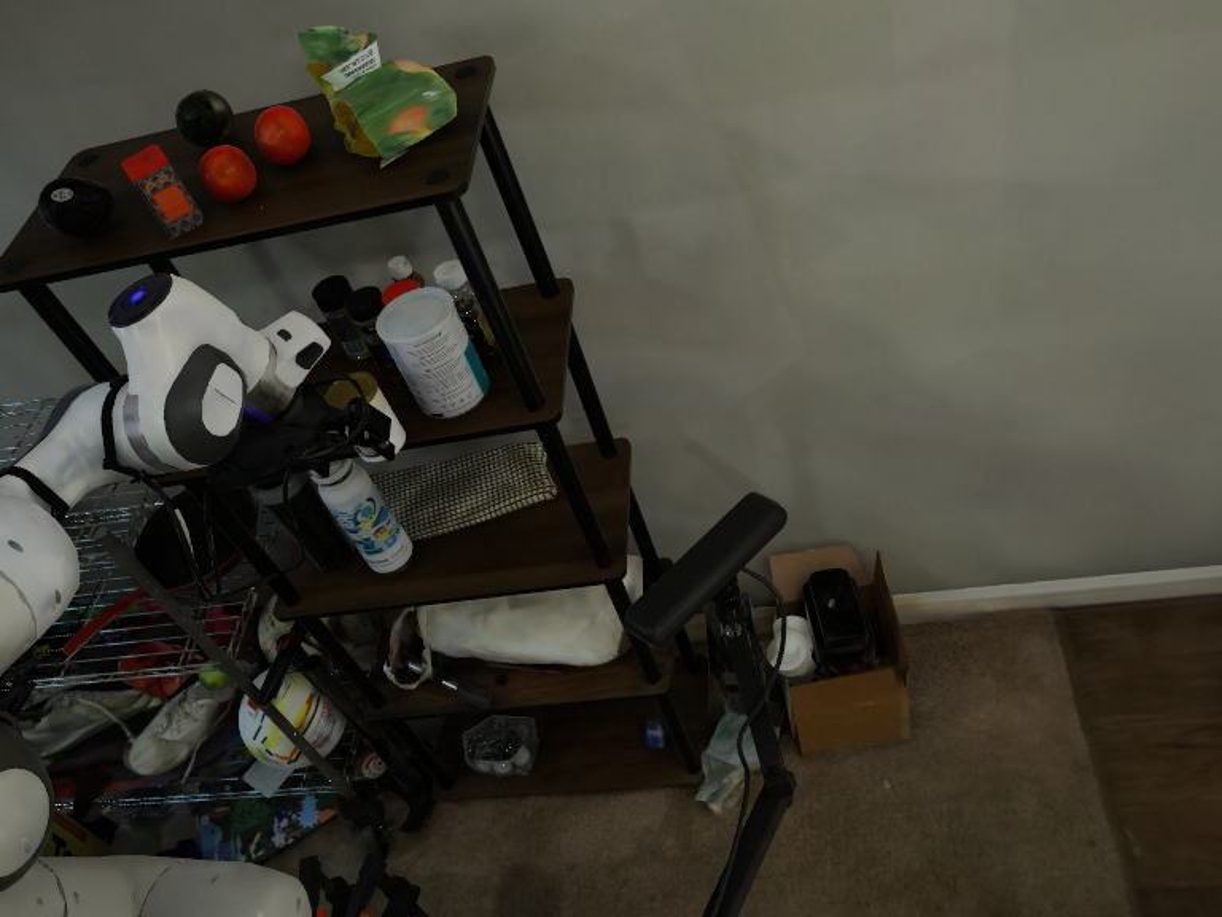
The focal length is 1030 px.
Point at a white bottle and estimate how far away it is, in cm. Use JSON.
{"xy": [368, 515], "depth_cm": 158.7}
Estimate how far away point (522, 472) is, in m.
1.750
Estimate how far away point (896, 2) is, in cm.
130.4
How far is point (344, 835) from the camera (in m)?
2.204
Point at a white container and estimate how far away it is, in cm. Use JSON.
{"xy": [449, 389], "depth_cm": 134.1}
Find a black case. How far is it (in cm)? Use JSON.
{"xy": [845, 636], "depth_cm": 192.0}
